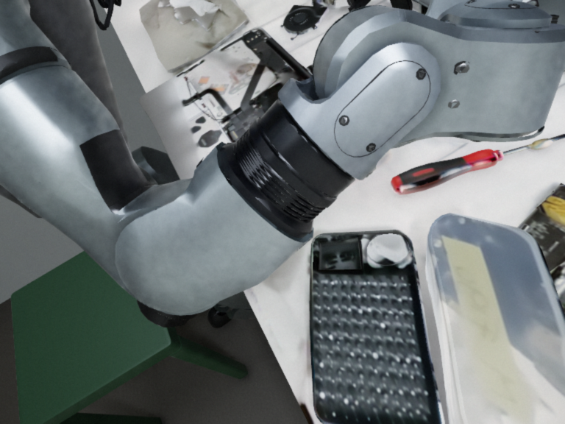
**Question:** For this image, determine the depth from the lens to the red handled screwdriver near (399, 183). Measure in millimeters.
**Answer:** 394 mm

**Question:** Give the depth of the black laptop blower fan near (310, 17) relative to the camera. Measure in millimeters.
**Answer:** 613 mm

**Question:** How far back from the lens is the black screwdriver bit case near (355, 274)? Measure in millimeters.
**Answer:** 346 mm

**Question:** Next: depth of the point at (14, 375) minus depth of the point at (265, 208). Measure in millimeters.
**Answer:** 1100 mm

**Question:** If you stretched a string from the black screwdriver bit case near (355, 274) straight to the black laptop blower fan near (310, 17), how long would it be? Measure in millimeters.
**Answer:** 466 mm

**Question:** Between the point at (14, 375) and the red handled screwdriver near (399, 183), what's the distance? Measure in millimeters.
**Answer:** 1485 mm

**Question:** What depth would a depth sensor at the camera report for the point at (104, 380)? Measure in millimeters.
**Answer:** 692 mm

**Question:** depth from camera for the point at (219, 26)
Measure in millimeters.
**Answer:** 654 mm

